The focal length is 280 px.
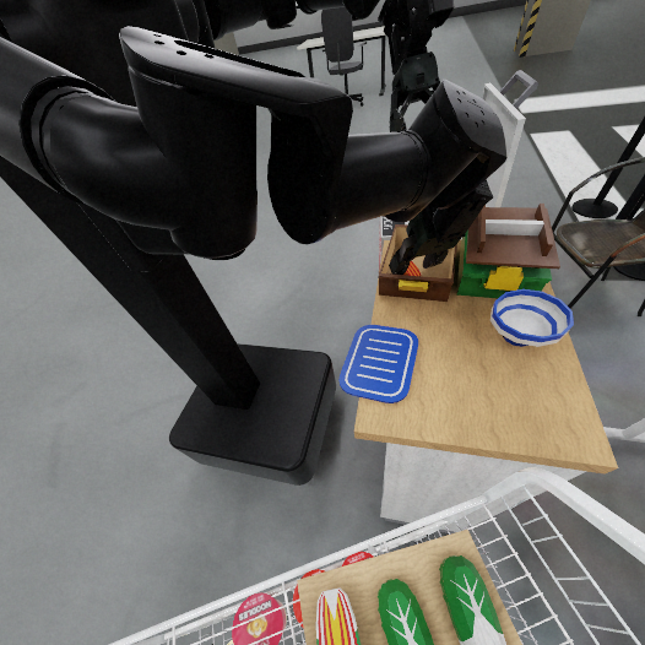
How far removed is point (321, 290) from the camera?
2.194 metres

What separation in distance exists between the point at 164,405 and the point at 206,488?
619 millimetres

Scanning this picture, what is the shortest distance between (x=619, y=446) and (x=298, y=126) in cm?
173.0

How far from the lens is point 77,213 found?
0.629 meters

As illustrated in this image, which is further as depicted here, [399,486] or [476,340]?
[399,486]

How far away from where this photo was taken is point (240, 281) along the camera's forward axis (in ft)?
7.956

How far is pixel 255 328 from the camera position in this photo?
1.999 m

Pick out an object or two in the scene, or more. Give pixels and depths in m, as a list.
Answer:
- blue slab (386, 380): 0.488 m
- brown lid (505, 227): 0.594 m
- cabbage (487, 630): 0.249 m
- chair (597, 245): 1.504 m

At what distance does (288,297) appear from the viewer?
2.188 m

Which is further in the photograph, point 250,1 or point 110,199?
point 250,1

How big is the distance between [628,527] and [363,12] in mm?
920

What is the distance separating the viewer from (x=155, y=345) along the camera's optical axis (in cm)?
202.0

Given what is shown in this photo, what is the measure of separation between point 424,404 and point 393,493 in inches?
16.60

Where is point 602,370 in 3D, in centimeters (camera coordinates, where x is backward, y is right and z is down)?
(-139.4, 143.8, 28.1)

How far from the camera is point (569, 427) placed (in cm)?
38.9

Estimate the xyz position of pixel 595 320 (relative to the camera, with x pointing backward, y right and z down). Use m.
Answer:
(-1.631, 1.582, 0.032)

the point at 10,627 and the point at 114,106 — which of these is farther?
the point at 10,627

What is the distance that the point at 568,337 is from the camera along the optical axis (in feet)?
1.658
